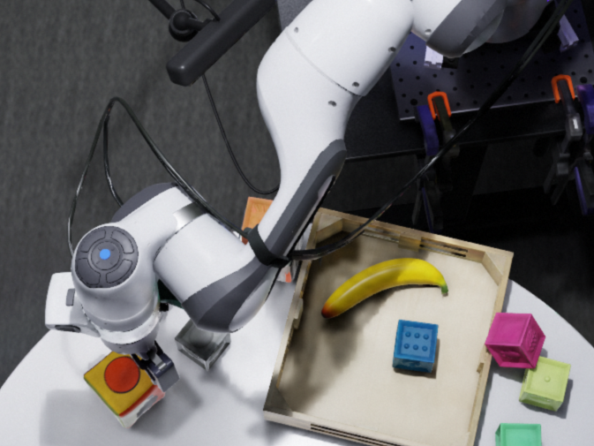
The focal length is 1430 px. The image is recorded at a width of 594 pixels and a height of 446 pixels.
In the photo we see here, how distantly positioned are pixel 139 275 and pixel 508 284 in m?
0.688

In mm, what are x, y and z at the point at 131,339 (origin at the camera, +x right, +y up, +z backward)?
(-191, -134, -1643)

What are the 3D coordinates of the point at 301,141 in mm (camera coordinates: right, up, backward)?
(5, 85, -1490)

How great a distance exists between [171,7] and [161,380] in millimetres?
448

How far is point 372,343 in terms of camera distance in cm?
198.5

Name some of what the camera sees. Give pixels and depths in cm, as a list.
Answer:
- yellow green block (549, 374): 192.1 cm
- blue cube (419, 346): 193.1 cm
- pink cube (504, 341): 190.1 cm
- yellow banana (353, 291): 197.6 cm

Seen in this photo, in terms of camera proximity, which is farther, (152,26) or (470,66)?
(152,26)

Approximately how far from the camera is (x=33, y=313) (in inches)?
109.48

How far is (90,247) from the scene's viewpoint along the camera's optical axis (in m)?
1.512

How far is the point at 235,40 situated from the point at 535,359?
0.617 meters

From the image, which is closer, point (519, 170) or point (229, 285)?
point (229, 285)

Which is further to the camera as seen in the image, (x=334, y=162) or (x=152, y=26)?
(x=152, y=26)

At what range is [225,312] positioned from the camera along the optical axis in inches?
60.41

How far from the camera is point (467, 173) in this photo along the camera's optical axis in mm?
2489

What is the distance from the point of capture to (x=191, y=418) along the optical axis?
195.3 centimetres

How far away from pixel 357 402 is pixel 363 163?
1001mm

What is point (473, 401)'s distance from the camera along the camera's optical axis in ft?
6.414

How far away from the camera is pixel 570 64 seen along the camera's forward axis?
6.915ft
